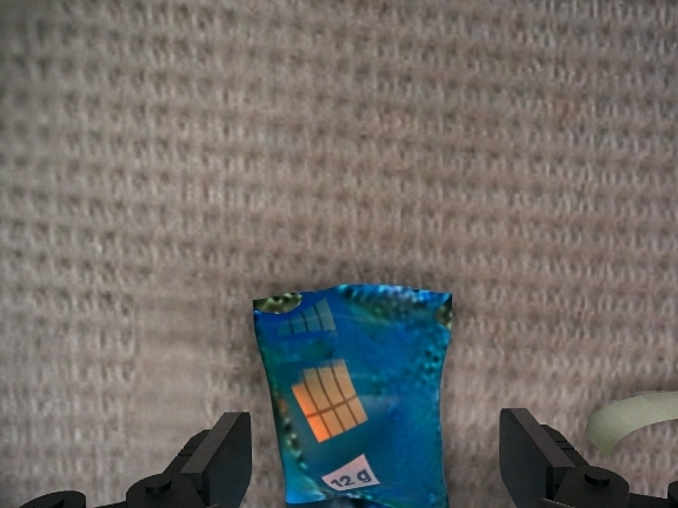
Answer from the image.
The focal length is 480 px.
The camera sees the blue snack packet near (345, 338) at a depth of 0.158 meters.
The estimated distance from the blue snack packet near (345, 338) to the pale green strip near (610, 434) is 0.093 meters.
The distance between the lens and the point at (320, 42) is 0.164 meters.
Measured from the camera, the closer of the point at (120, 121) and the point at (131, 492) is the point at (131, 492).
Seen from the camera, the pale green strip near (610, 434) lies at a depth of 0.153 meters.
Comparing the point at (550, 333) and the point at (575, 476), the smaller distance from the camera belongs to the point at (575, 476).
